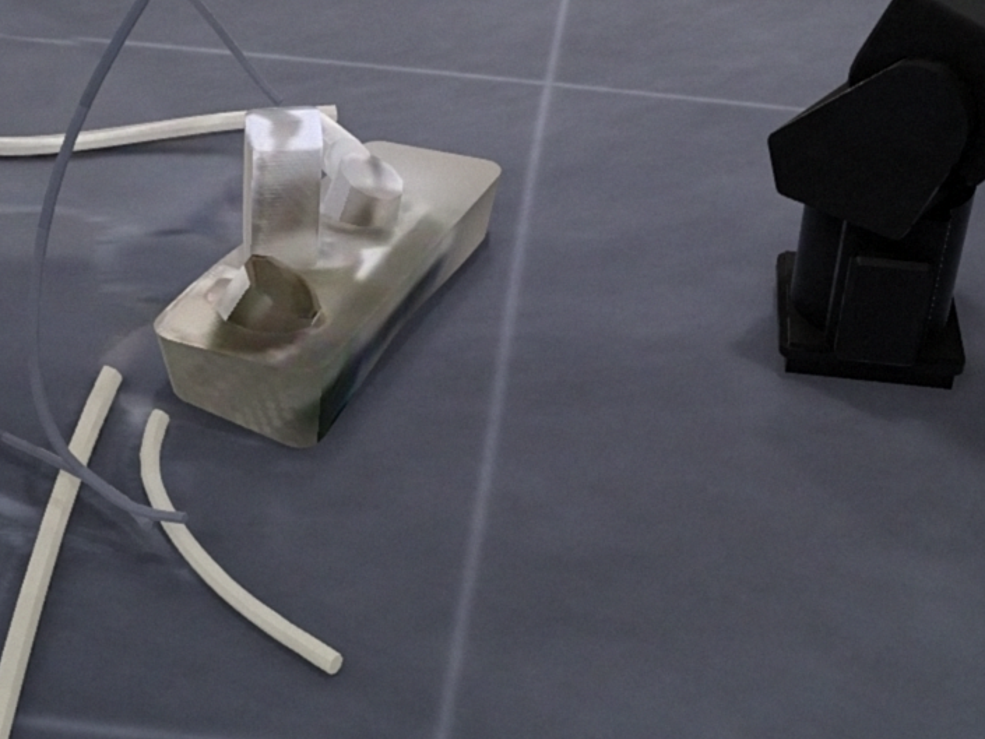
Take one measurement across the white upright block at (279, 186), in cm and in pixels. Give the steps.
Actual size ~ 2.5 cm
Opposite edges: (243, 186), (321, 188)
Size in the image = sqrt((321 - 243)**2 + (188 - 186)**2) = 78 px
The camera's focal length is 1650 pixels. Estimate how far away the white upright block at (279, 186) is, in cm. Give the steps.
Distance = focal length * actual size / size in the image = 1650 * 2.5 / 78 = 52.9 cm
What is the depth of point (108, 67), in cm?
46.4
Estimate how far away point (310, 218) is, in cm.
54.8
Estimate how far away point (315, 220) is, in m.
0.549
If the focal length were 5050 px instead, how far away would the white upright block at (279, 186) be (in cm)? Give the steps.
Distance = focal length * actual size / size in the image = 5050 * 2.5 / 78 = 161.9 cm
